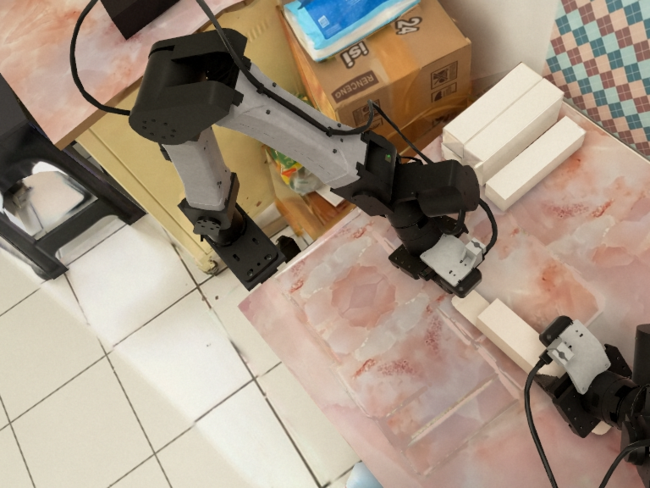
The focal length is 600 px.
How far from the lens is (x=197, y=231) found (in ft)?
2.988

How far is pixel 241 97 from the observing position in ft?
1.957

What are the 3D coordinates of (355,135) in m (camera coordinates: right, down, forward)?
(0.036, -0.124, 0.695)

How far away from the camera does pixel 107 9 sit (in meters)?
0.908

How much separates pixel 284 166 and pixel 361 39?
0.295 m

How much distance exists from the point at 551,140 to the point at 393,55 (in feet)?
0.914

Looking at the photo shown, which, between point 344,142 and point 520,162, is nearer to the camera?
point 344,142

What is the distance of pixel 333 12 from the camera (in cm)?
92.9

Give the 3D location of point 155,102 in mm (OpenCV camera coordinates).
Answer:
(-169, -141, 600)

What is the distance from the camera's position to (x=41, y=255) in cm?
164.4

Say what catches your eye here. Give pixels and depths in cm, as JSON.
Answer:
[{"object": "white box", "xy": [462, 131], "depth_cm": 90.4}]

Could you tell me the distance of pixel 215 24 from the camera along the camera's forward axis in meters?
0.569

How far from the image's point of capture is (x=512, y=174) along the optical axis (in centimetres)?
90.4

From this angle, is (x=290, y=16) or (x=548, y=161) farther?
(x=290, y=16)

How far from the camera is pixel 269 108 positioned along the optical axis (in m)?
0.620

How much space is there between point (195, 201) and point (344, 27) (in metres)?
0.360

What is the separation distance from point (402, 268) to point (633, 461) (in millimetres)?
359

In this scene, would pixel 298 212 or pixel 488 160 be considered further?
pixel 298 212
